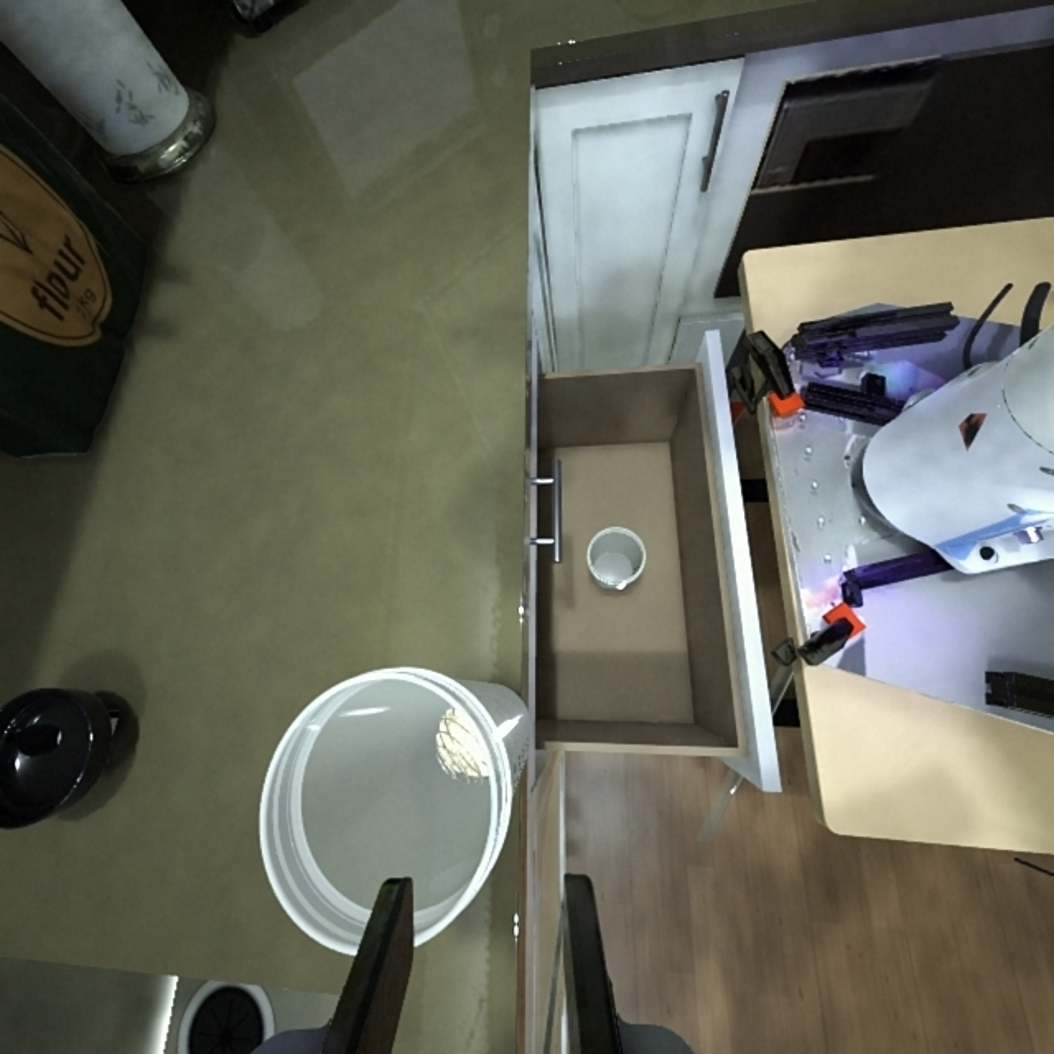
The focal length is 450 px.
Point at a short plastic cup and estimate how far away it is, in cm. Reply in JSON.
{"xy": [618, 565], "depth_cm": 83.6}
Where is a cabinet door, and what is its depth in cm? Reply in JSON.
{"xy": [654, 125], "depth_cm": 66.5}
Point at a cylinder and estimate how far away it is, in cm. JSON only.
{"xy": [127, 170], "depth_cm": 58.3}
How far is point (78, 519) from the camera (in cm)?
44.7
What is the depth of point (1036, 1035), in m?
0.90
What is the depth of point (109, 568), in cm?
42.6
